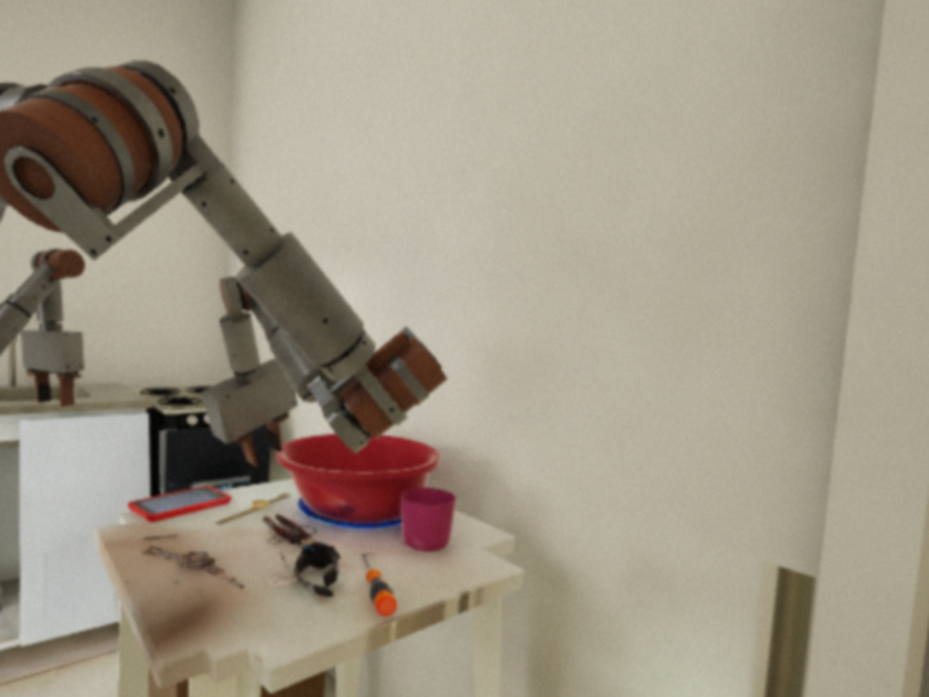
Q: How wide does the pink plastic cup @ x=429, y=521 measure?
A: I'd say 9 centimetres.
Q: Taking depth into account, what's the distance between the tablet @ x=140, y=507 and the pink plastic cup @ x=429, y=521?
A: Around 59 centimetres, point to point.
